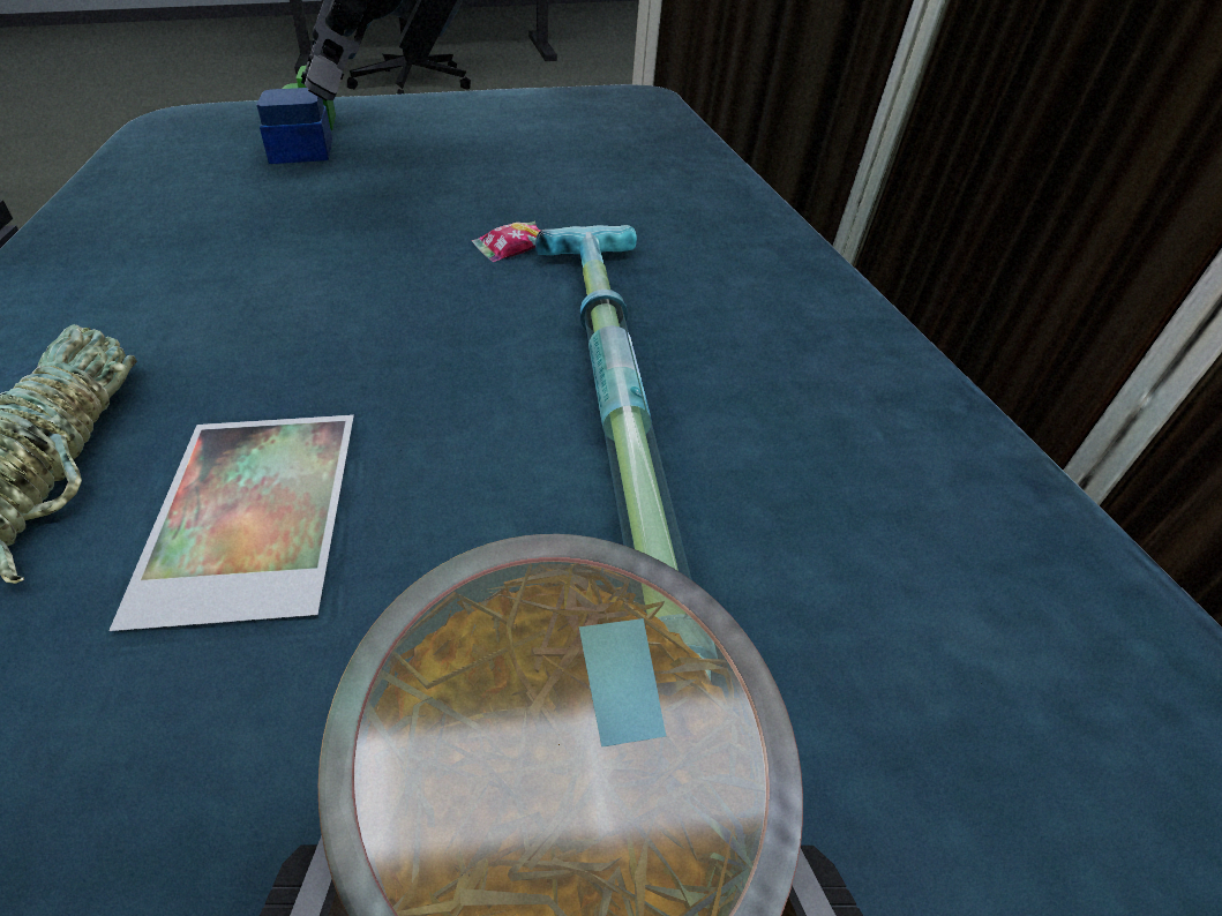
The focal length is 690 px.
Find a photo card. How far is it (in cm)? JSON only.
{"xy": [234, 527], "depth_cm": 34.4}
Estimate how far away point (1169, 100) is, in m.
0.684
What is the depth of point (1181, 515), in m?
0.749
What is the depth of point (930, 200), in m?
0.979
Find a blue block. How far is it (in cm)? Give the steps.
Location: (283, 117)
Opposite edges: (289, 89), (300, 162)
Size in pixels = √((300 − 289)² + (162 − 89)²) = 74 px
Physical size ≈ 7.8 cm
Distance = focal length × physical size ÷ size in pixels = 690 × 7.8 ÷ 74 = 72.7 cm
